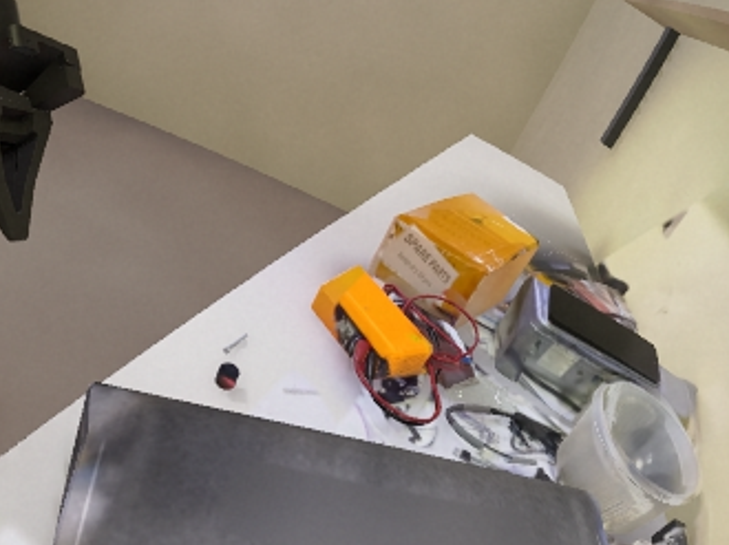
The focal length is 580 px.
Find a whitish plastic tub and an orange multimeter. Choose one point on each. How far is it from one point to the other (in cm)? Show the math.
Whitish plastic tub: pixel (648, 451), depth ≈ 55.3 cm
Orange multimeter: pixel (374, 316), depth ≈ 55.8 cm
Difference across the image ≈ 34.9 cm
Depth difference = 55.8 - 55.3 = 0.5 cm
Distance = sqrt(difference across the image^2 + depth difference^2) = sqrt(34.9^2 + 0.5^2) = 34.9 cm
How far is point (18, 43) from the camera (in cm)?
23.9
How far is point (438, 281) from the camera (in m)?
0.62
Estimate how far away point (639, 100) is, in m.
1.07
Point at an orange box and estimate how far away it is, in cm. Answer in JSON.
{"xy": [420, 257], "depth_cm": 62.2}
